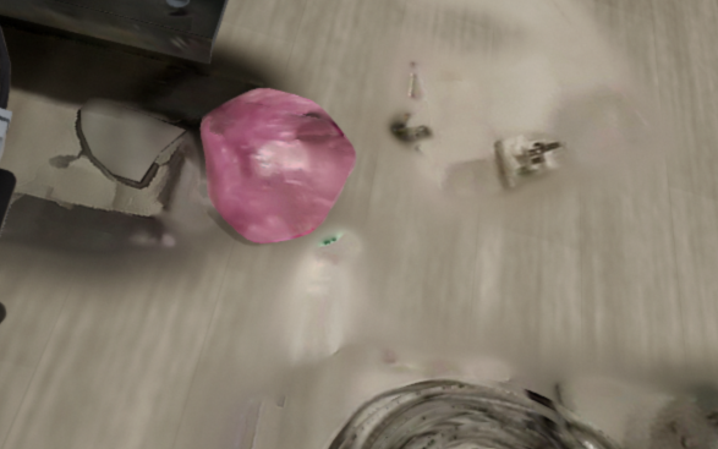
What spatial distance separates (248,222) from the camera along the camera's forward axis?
0.793 metres

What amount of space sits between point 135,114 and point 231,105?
119 mm

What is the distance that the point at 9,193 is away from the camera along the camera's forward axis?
38.2 cm

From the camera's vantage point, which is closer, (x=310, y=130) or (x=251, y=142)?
(x=251, y=142)

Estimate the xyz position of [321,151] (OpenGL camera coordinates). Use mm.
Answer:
(-46, 89, -842)

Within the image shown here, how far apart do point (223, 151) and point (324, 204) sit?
135 mm

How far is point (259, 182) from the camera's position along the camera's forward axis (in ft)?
2.599

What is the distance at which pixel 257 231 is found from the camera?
0.793 metres

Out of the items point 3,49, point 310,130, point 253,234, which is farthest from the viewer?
point 310,130

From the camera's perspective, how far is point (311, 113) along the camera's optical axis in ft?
2.863

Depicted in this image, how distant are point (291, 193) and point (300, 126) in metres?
0.099

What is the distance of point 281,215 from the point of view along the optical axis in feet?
2.607

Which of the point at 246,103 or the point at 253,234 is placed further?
the point at 246,103

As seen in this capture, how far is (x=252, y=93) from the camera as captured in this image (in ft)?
2.918

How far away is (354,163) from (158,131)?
0.807 ft

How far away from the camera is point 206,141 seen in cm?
84.1

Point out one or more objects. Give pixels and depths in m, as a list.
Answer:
- pink plastic bag (266, 185): 0.793 m

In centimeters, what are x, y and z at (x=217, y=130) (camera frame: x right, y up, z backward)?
(-17.0, 11.3, -82.9)
